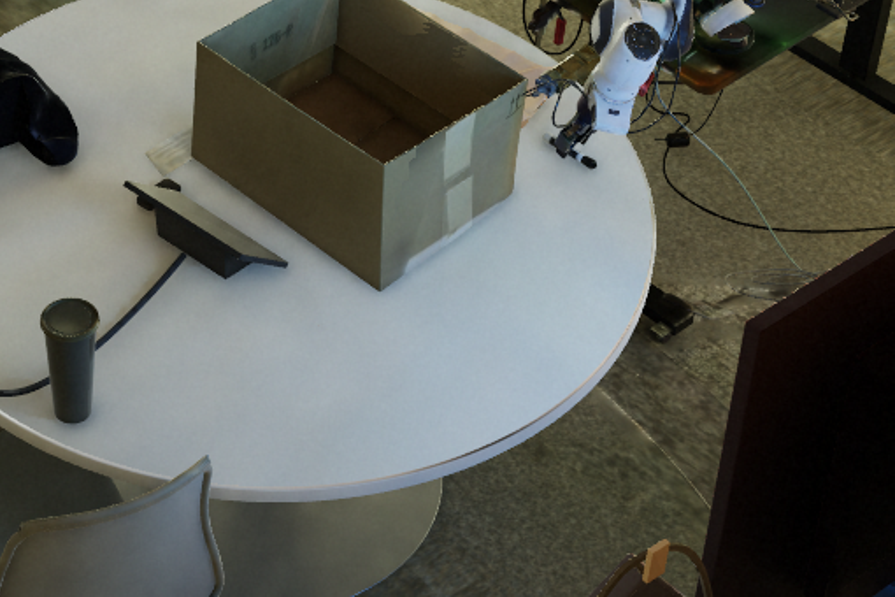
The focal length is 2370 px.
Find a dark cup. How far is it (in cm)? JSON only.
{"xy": [71, 346], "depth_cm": 366.8}
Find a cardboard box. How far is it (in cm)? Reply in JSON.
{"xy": [400, 162], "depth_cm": 394.8}
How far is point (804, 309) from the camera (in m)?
2.556
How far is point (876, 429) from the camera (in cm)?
277.0
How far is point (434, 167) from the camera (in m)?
4.030
